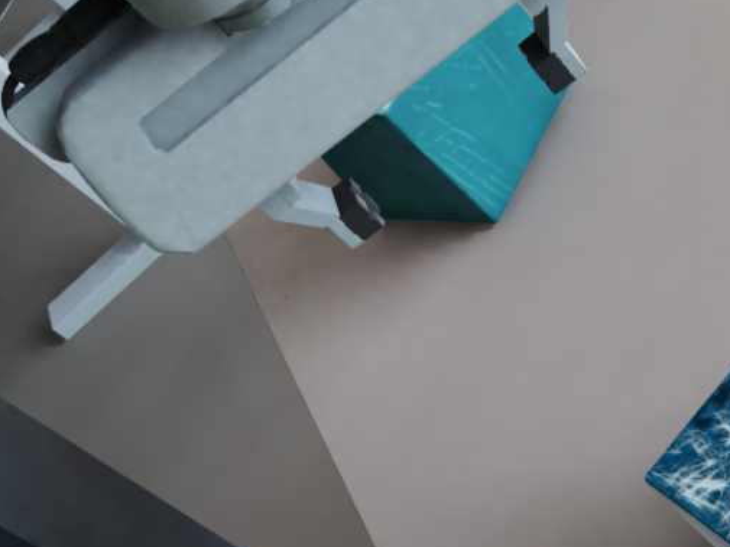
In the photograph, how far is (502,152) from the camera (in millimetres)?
632

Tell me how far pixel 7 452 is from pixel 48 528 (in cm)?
6.2

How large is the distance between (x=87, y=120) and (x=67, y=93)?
12 mm

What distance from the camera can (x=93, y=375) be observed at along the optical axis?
2.230 metres

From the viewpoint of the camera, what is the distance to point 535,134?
64.6 cm

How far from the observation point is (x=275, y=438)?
1860mm

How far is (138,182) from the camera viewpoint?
1.515 feet

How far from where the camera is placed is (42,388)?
230.5 centimetres

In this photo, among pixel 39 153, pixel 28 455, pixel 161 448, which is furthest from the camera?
pixel 39 153

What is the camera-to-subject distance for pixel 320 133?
0.464 metres

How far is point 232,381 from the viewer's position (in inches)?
78.35

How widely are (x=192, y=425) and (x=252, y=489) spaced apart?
0.198 meters

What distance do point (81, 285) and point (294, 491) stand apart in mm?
729

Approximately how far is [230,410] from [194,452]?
0.246 ft

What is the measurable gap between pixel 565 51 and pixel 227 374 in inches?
61.78

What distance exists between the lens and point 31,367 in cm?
236.8

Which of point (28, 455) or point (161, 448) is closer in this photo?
point (28, 455)

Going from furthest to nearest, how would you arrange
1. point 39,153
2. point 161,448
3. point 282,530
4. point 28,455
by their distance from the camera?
point 39,153
point 161,448
point 282,530
point 28,455

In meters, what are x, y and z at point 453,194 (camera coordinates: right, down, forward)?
(0.040, -0.036, 0.627)

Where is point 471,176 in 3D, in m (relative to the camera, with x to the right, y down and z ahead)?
(0.048, -0.044, 0.622)

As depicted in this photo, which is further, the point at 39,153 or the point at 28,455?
the point at 39,153

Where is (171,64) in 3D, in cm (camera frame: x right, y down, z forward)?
(-6.1, -6.6, 43.7)
